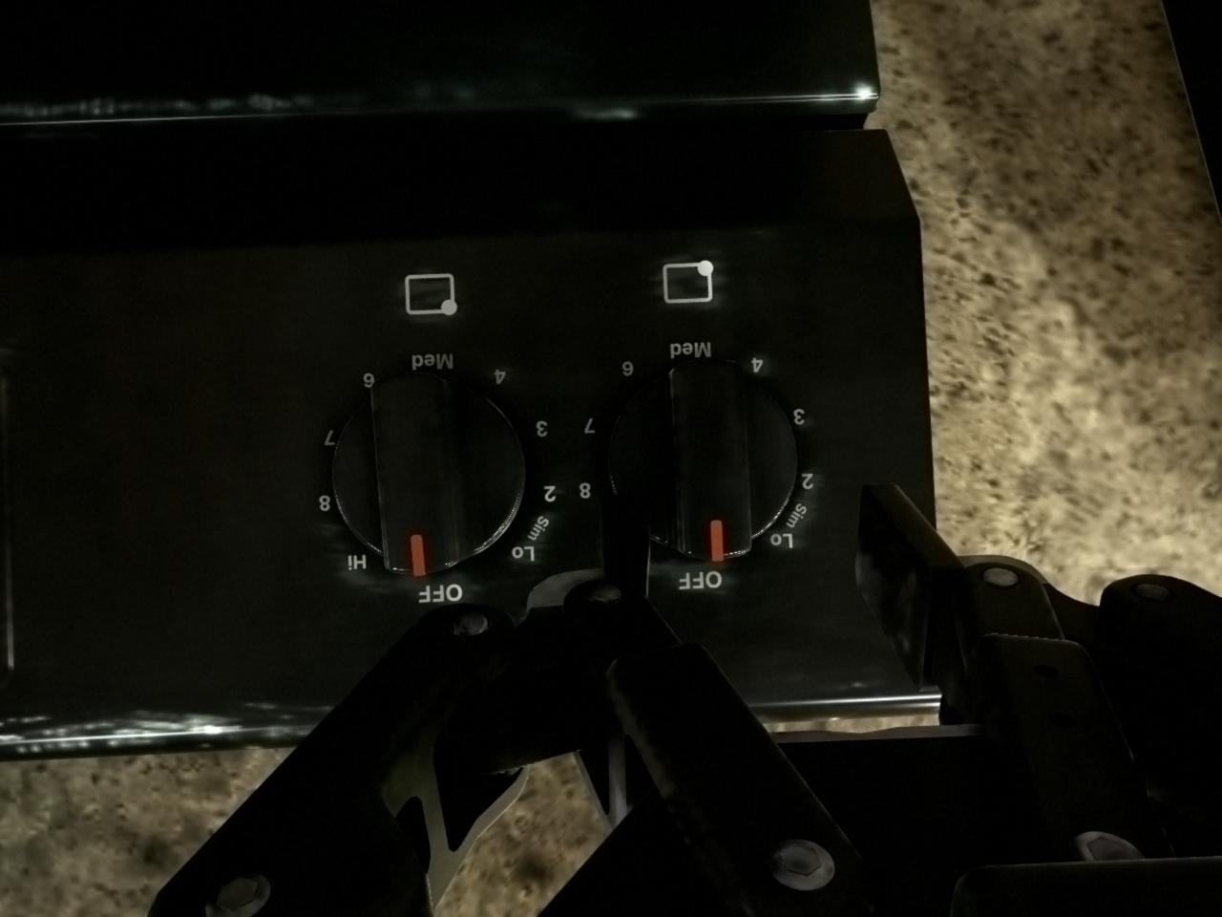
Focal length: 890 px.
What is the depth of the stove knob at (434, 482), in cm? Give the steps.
Actual span: about 5.0 cm
Endpoints: (345, 426), (507, 527)
Span in the image = sqrt((507 - 345)^2 + (527 - 426)^2) = 191 px
Depth = focal length * actual span / span in the image = 890 * 5.0 / 191 = 23.3 cm
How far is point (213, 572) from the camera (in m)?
0.245
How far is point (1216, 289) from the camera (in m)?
0.374
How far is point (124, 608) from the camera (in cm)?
24.5
